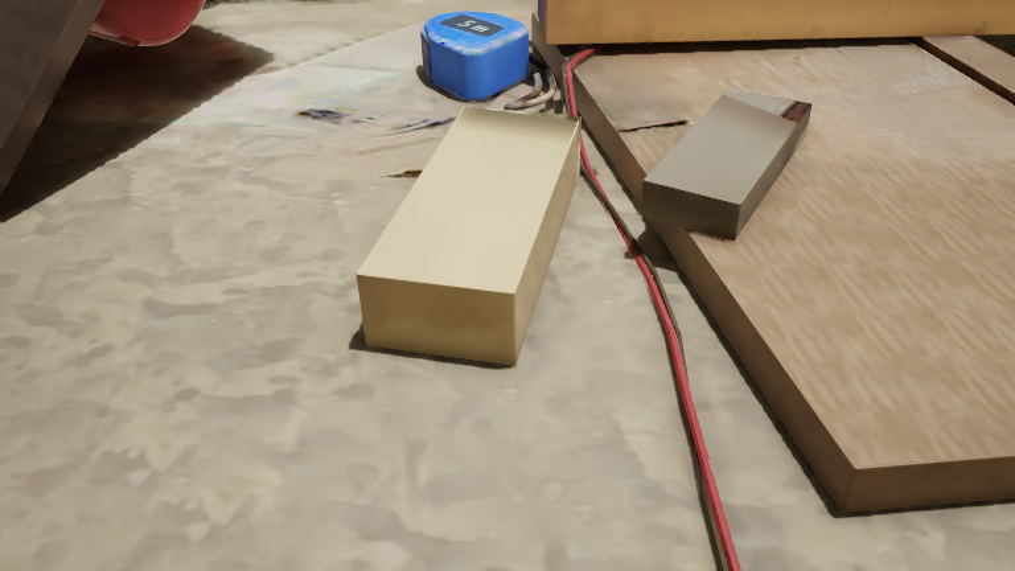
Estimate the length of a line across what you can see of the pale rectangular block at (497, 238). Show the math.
True span ≈ 6.8 cm
Endpoints: (399, 206), (552, 257)
Span in pixels = √((552 - 399)² + (257 - 206)²) = 161 px
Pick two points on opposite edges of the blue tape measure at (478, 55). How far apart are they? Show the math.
True span ≈ 8.4 cm
Endpoints: (421, 41), (553, 75)
Span in pixels = √((553 - 421)² + (75 - 41)²) = 136 px
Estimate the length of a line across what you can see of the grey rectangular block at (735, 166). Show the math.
True span ≈ 4.4 cm
Endpoints: (687, 133), (769, 189)
Span in pixels = √((769 - 687)² + (189 - 133)²) = 99 px
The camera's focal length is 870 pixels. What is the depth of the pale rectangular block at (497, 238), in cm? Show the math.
Depth = focal length × true span / span in pixels = 870 × 6.8 / 161 = 36.7 cm
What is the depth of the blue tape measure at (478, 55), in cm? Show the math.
Depth = focal length × true span / span in pixels = 870 × 8.4 / 136 = 53.7 cm
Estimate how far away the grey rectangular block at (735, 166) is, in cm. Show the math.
Depth = focal length × true span / span in pixels = 870 × 4.4 / 99 = 38.7 cm
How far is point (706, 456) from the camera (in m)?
0.278
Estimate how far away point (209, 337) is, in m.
0.342
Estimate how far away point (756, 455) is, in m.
0.287
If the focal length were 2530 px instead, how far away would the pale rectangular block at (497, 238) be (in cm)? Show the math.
Depth = focal length × true span / span in pixels = 2530 × 6.8 / 161 = 106.9 cm
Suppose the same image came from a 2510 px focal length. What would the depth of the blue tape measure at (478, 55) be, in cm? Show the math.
Depth = focal length × true span / span in pixels = 2510 × 8.4 / 136 = 155.0 cm
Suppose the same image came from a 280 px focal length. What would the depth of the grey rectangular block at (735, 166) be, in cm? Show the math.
Depth = focal length × true span / span in pixels = 280 × 4.4 / 99 = 12.4 cm
